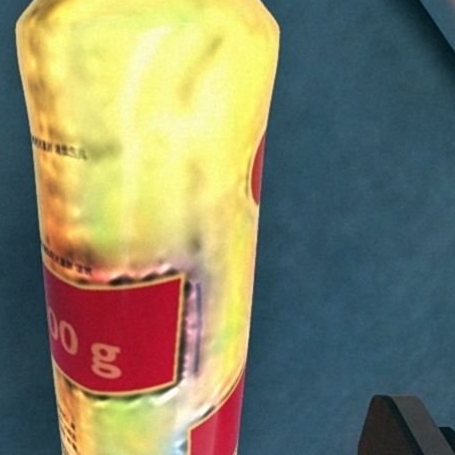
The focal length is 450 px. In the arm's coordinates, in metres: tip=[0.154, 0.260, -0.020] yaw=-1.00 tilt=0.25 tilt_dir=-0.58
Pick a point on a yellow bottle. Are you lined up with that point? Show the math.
Yellow bottle: at (200, 46)
Where the gripper would land: (141, 362)
Gap right in the image: about 0.012 m
Gap up in the image: about 0.070 m
Image right, in the arm's axes = (cos(yaw), sin(yaw)) = (cos(-1.00), sin(-1.00)) = (0.540, -0.841)
Image up, in the arm's axes = (-sin(yaw), cos(yaw)) = (0.841, 0.540)
Move = gap right * image right + gap up * image up = 0.012 * (0.540, -0.841) + 0.070 * (0.841, 0.540) = (0.065, 0.028) m
Target = tip + move = (0.154, 0.260) + (0.065, 0.028) = (0.219, 0.288) m
Distance to move = sqrt(0.065^2 + 0.028^2) = 0.071 m
Lined up (within 0.02 m)? 0.071 >= 0.02, so no
